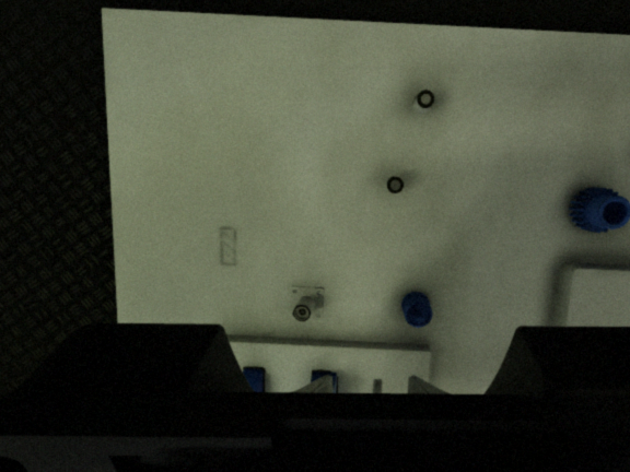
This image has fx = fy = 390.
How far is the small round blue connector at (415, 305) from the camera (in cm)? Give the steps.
True size ≈ 1.9 cm
Edge pixels: (411, 291), (422, 326)
Size in the image = √((422 - 411)² + (326 - 291)²) = 37 px
Depth = focal length · true size / size in the image = 390 · 1.9 / 37 = 20.0 cm
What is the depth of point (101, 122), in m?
0.201
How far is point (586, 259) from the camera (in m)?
0.203
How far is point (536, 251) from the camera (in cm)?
20.3
